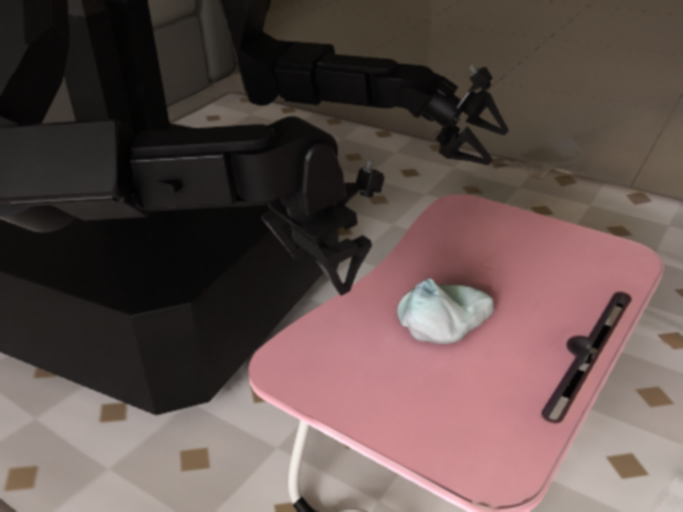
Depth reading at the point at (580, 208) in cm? Around 168.0 cm
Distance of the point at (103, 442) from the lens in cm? Around 110.1 cm
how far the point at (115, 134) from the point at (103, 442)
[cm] Around 62.1 cm
